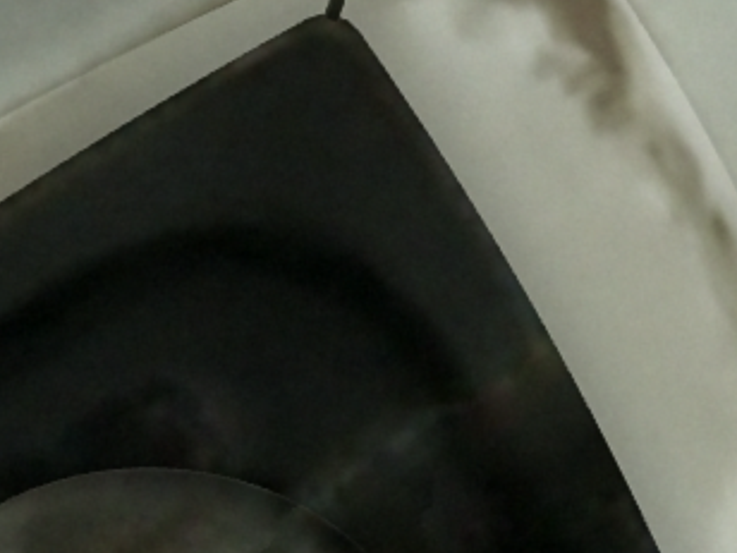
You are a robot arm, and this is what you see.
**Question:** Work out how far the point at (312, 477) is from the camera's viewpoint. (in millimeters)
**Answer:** Approximately 140mm.

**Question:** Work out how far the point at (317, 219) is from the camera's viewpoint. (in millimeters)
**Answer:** Approximately 138mm.

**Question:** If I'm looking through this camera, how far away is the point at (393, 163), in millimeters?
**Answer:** Approximately 141mm.

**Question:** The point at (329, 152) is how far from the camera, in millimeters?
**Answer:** Approximately 140mm.

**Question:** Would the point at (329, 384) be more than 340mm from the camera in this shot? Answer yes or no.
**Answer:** No.

